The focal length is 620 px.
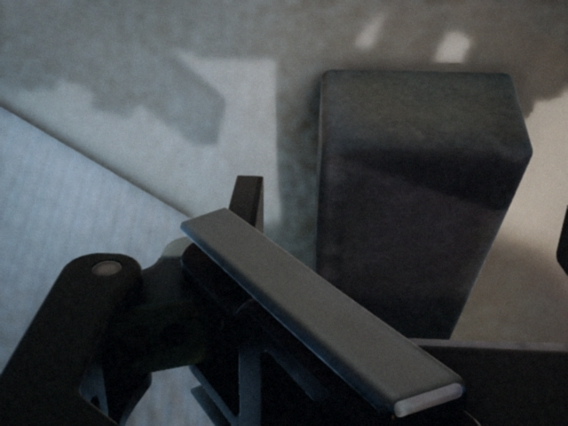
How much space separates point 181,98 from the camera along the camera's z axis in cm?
17.3

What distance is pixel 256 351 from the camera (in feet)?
0.313

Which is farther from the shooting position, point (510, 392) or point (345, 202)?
point (345, 202)

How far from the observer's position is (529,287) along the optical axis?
0.807ft

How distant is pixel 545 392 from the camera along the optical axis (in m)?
0.088

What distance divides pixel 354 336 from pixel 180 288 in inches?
1.71

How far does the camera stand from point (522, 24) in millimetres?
151

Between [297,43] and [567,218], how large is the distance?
81 mm

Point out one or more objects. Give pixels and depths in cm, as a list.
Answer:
- dark gray block (435, 166): 14.7 cm

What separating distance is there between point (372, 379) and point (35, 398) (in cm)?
4.4

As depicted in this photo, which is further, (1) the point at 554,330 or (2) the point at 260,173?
(1) the point at 554,330

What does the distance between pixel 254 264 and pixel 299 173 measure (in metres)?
0.100

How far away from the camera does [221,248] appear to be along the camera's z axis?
103 millimetres

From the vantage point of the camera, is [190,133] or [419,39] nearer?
[419,39]

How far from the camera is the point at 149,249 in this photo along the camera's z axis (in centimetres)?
19.4

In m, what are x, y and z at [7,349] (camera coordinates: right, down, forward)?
(-0.064, 0.032, 0.145)

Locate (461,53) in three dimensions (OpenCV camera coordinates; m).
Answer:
(0.045, -0.040, 0.158)

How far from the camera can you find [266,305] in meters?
0.090
